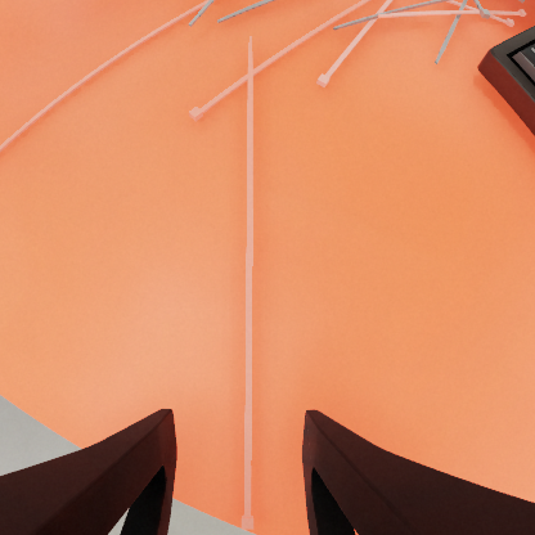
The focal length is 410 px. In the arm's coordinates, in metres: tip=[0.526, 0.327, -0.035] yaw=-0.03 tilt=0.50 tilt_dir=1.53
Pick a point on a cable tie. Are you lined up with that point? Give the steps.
Cable tie: at (246, 525)
Going straight down, the gripper lands at: (240, 416)
Offset right in the image ≈ 0.002 m
Offset up in the image ≈ -0.036 m
Image right, in the arm's axes = (cos(yaw), sin(yaw)) = (cos(-0.03), sin(-0.03)) = (1.000, -0.030)
Image up, in the arm's axes = (-sin(yaw), cos(yaw)) = (0.030, 1.000)
Move = offset right × image right + offset up × image up = 0.002 × (1.000, -0.030) + (-0.036) × (0.030, 1.000) = (0.001, -0.036) m
Target = tip + move = (0.526, 0.327) + (0.001, -0.036) = (0.527, 0.291) m
Length of the move = √(0.001² + (-0.036)²) = 0.036 m
Lined up (within 0.02 m)? 0.036 ≥ 0.02, so no
